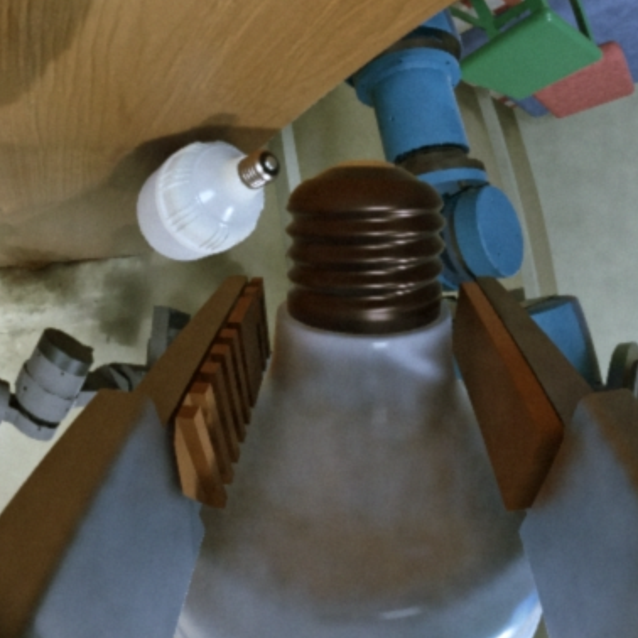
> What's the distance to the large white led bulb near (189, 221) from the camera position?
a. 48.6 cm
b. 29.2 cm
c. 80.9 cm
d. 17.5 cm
b
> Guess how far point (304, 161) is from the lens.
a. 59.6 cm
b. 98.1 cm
b
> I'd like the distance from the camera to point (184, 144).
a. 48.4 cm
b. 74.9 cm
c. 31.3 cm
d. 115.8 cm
c
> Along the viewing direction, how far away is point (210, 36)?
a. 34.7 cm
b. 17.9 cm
b
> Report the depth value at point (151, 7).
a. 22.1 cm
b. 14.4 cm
b
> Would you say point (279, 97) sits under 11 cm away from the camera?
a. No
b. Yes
a
